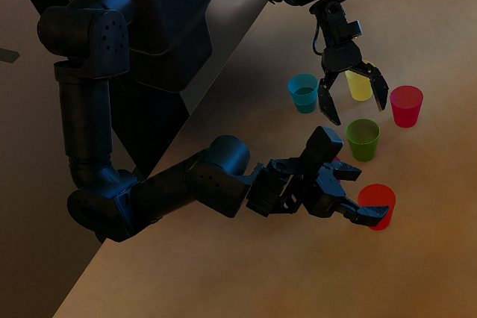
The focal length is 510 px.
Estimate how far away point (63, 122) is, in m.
0.916
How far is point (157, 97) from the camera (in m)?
1.380
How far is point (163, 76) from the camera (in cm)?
114.4
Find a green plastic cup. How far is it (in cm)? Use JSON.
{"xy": [367, 136], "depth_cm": 122.2}
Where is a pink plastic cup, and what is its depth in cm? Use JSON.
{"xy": [406, 97], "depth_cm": 125.4}
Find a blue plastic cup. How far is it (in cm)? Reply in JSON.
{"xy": [304, 83], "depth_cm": 133.4}
